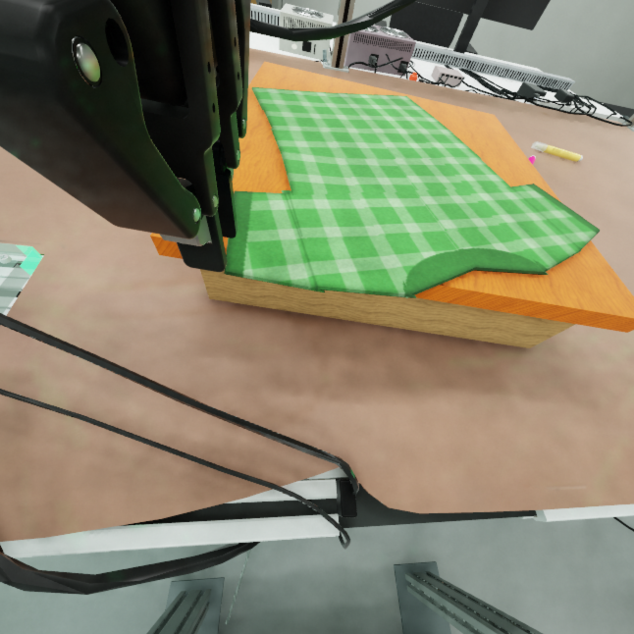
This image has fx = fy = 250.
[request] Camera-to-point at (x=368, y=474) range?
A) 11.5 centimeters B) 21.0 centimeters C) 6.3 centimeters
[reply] B
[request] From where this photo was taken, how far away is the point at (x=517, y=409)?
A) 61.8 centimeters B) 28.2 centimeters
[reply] B
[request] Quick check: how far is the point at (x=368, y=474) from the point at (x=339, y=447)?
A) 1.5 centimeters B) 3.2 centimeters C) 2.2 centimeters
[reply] B
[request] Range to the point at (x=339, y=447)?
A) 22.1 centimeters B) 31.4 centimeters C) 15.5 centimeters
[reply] A
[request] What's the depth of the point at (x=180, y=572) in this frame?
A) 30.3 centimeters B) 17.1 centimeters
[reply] B
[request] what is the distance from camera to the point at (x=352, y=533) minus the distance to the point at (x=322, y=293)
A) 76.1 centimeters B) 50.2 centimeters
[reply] B
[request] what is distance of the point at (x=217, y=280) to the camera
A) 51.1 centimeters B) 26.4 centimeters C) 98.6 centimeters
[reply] B
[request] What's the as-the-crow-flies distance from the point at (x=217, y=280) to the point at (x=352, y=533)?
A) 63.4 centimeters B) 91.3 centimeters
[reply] B
